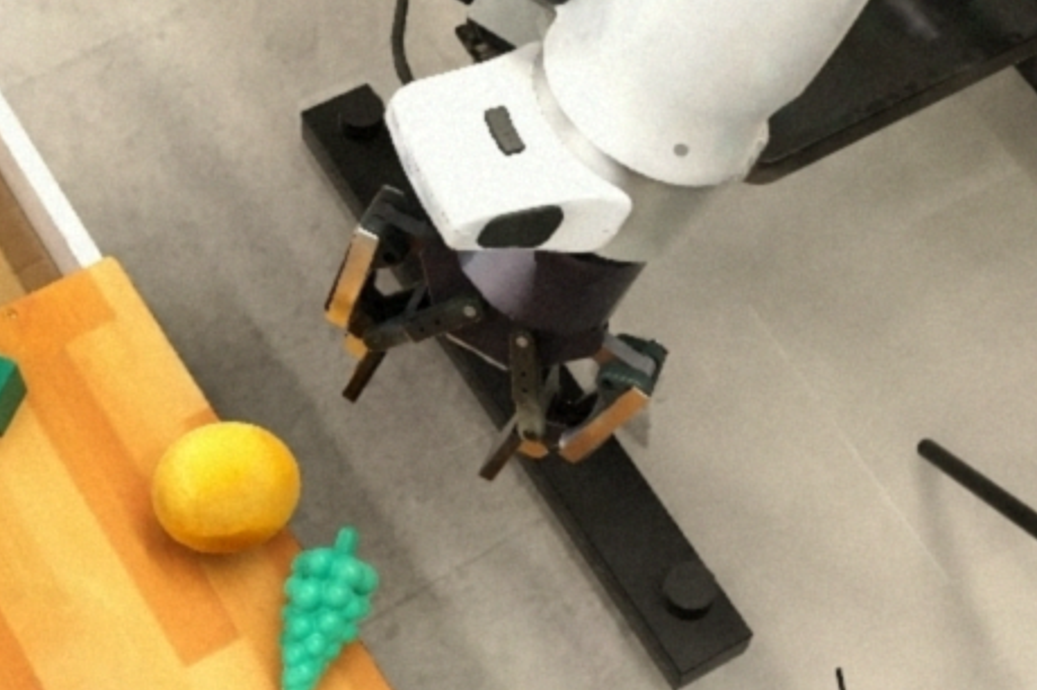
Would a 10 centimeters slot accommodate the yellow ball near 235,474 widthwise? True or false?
true
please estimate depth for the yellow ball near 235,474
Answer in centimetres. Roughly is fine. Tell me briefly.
The range from the camera to the yellow ball near 235,474 is 92 centimeters.
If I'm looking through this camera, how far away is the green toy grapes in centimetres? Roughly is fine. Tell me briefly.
The camera sees the green toy grapes at a depth of 92 centimeters.
